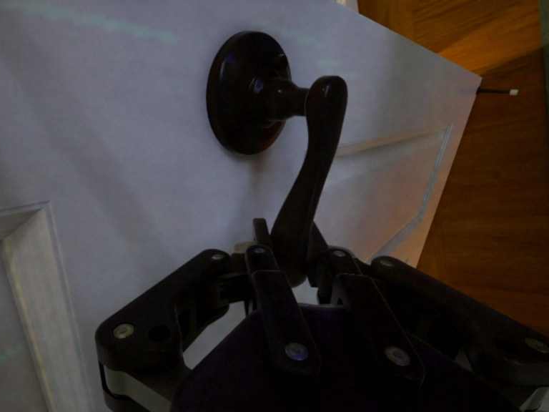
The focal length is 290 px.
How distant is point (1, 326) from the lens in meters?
0.10

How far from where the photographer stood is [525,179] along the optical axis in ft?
2.71

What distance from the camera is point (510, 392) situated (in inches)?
3.37

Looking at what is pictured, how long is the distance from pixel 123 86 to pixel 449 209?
1021mm

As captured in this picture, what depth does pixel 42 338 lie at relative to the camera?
0.12 m

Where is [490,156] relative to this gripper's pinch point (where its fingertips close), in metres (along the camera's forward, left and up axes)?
(0.683, -0.571, 0.151)

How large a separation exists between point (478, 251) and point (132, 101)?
105.6 centimetres

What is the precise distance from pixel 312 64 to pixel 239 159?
8.8 cm

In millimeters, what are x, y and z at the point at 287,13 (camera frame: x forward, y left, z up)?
(166, -6, 110)

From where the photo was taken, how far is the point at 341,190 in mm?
319

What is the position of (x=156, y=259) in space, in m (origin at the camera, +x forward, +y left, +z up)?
(0.144, 0.062, -0.028)

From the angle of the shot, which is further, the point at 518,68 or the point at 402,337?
the point at 518,68

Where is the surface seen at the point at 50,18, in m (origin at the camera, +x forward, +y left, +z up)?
(0.082, 0.071, 0.059)

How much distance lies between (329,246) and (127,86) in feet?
0.38

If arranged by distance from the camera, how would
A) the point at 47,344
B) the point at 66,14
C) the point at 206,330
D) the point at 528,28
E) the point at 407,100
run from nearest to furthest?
the point at 66,14, the point at 47,344, the point at 206,330, the point at 407,100, the point at 528,28

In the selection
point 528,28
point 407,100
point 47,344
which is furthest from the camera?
point 528,28

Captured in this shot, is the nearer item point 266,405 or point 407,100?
point 266,405

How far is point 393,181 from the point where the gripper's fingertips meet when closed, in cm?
34.9

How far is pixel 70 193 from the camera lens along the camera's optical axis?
102 mm

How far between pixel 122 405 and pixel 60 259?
0.06 meters

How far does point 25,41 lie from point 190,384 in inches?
4.30

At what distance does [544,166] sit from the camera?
2.623ft

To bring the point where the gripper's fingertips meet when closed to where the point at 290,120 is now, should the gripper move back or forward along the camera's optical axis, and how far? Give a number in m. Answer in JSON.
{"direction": "forward", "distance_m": 0.028}

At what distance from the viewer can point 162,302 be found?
8.7cm

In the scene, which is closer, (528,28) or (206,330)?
(206,330)

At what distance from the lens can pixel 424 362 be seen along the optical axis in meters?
0.08

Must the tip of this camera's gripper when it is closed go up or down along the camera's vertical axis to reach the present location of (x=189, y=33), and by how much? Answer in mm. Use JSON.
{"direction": "up", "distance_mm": 92}
